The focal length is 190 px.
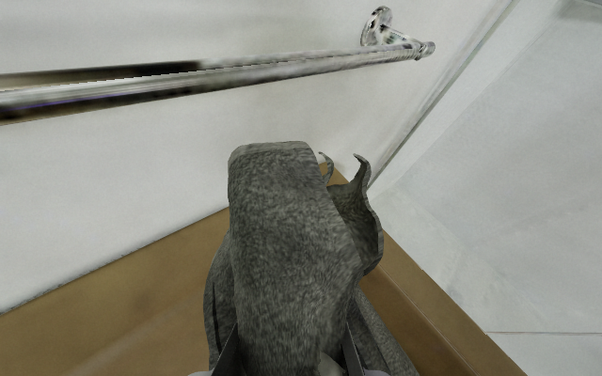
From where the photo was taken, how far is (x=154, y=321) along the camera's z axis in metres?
0.235

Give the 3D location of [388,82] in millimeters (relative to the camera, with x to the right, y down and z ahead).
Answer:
(180, -217, 387)

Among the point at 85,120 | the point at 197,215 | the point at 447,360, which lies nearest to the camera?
the point at 85,120

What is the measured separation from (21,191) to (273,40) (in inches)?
9.96

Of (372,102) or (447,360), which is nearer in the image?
(372,102)

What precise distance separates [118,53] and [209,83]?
0.086 m

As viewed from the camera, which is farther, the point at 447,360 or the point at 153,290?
the point at 447,360

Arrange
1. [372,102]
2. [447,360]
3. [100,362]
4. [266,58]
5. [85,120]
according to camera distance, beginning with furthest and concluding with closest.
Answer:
[447,360] → [372,102] → [100,362] → [85,120] → [266,58]

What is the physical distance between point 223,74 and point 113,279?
1.024ft

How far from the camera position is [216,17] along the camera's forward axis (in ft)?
0.493

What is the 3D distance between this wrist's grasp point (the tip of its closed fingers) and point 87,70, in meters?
0.163

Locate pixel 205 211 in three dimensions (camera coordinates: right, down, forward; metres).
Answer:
(-0.164, 0.041, 0.323)

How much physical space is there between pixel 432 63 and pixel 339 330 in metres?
0.588

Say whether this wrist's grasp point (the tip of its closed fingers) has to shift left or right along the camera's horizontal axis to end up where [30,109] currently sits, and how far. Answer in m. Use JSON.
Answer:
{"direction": "left", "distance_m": 0.103}

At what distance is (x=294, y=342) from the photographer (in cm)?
8.1

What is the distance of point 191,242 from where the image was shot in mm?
297

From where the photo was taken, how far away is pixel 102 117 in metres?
0.152

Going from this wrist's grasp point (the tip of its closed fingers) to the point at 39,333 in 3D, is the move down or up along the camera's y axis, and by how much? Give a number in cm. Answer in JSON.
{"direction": "down", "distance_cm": 7.9}

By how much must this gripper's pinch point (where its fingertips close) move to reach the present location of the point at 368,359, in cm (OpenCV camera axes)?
(4.5, 1.8, 0.4)

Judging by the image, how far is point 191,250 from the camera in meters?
0.290

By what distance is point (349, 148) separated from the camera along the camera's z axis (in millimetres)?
509

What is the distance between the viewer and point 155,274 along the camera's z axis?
0.264m

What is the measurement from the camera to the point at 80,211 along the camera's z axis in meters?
0.194

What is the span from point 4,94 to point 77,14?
0.270 feet

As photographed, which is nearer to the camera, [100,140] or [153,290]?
[100,140]

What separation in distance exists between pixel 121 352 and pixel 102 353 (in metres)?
0.016

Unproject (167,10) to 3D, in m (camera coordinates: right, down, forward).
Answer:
(-0.093, -0.124, 0.132)
